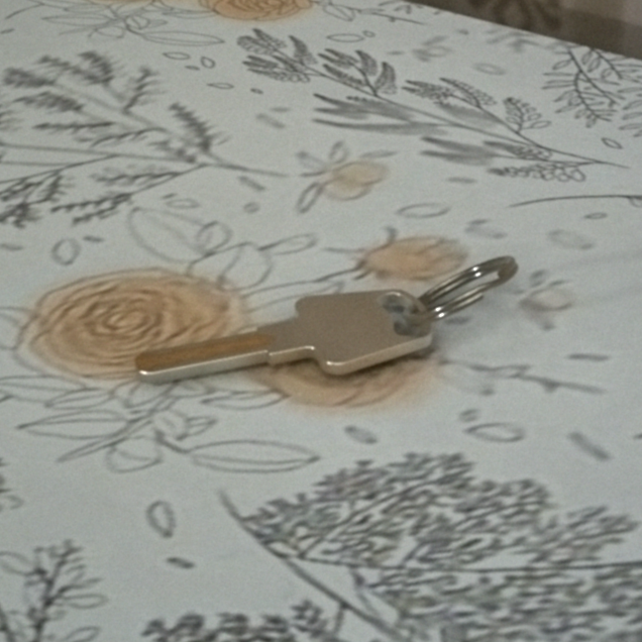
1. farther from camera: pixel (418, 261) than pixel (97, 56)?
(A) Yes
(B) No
(B) No
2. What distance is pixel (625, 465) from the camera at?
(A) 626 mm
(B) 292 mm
(B) 292 mm
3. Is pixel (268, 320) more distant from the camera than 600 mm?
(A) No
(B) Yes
(A) No
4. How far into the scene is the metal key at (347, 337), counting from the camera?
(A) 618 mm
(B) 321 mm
(B) 321 mm
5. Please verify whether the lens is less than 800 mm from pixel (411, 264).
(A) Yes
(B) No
(A) Yes
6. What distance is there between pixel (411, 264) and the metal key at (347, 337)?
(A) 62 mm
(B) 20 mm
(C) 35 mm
(C) 35 mm
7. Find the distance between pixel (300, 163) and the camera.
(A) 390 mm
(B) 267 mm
(A) 390 mm
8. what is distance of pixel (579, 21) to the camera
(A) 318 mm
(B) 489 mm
(B) 489 mm
